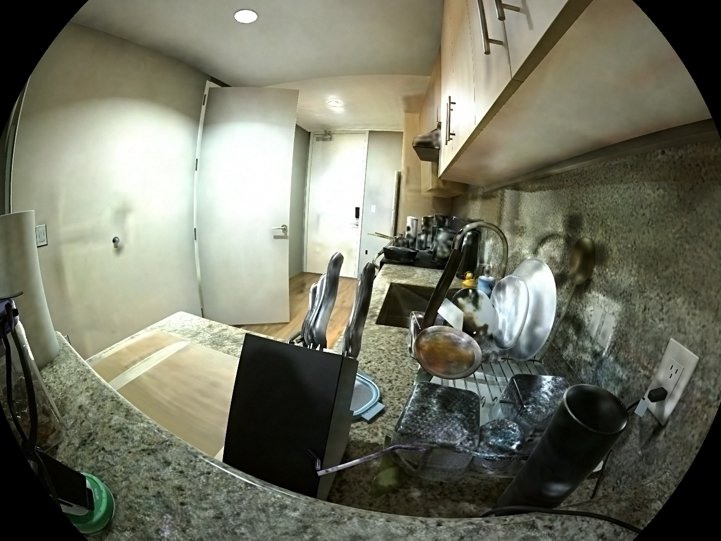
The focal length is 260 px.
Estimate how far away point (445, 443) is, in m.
0.288
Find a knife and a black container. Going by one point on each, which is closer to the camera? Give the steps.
Knife: pixel (357, 332), depth: about 31.4 cm
Black container: pixel (550, 478), depth: about 16.0 cm
Compare the depths: 16.0 < 31.4
Closer: black container
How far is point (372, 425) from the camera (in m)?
0.420
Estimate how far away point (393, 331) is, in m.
0.799
